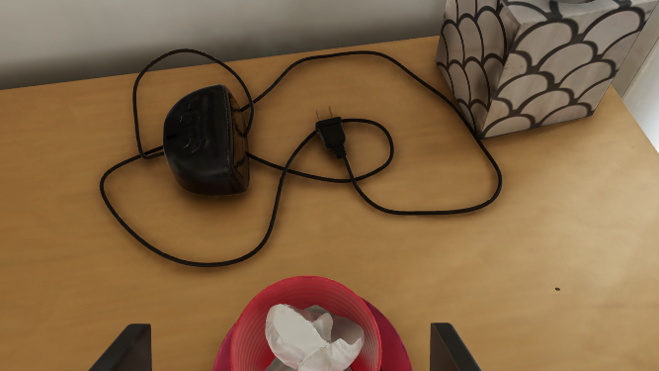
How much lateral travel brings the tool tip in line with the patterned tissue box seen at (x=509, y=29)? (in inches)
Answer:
right: 5.9
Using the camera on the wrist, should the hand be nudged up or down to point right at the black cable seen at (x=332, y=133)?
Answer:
up
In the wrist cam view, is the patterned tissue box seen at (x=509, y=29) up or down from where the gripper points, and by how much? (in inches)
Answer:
up: 5.3
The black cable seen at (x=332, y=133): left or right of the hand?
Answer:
right
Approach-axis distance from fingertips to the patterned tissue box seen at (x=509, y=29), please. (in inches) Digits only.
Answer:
8.5
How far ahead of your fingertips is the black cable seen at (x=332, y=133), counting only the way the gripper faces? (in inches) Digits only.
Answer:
11.3
